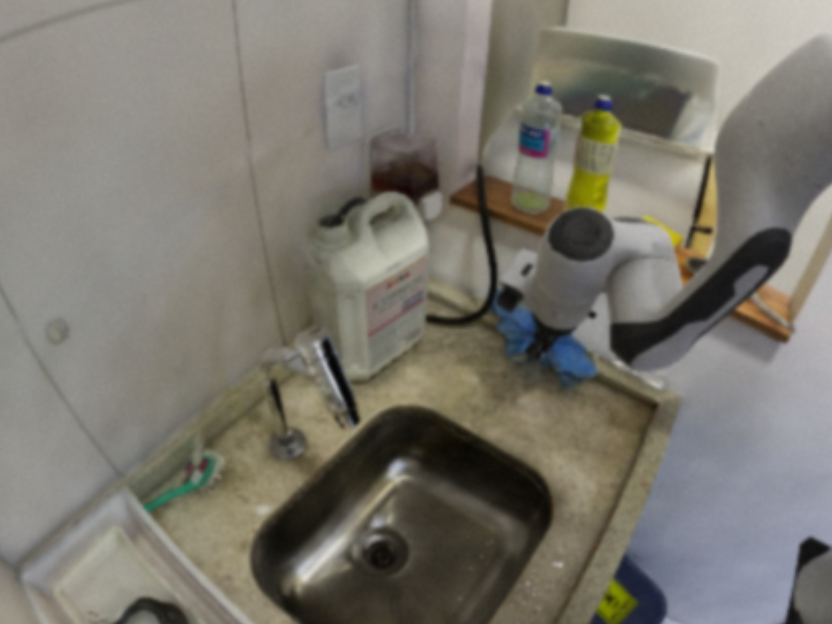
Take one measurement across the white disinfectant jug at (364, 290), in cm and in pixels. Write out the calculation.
Real span: about 18.2 cm
Edge pixels: (311, 298), (427, 281)
Span in pixels = sqrt((427 - 311)^2 + (298 - 281)^2) = 117 px
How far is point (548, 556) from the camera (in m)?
0.558
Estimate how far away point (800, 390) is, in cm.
57.0
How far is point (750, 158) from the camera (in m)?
0.303
